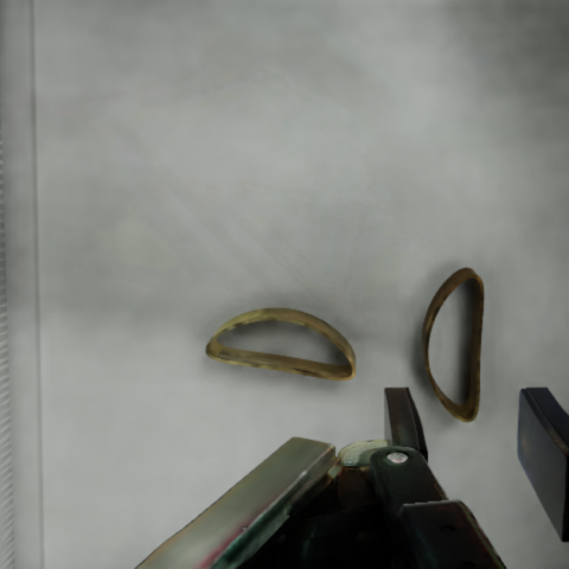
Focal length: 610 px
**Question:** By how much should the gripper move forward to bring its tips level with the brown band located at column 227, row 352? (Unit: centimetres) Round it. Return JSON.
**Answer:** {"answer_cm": 5}

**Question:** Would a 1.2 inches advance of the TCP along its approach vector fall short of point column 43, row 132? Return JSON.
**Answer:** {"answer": true}

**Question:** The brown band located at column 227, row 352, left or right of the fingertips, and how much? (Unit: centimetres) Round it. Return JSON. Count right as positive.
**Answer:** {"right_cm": -7}

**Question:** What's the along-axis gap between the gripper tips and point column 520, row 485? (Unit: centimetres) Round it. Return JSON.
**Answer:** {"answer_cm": 5}

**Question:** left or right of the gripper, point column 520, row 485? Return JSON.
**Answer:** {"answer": "right"}

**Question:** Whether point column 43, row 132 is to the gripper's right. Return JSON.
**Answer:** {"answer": false}

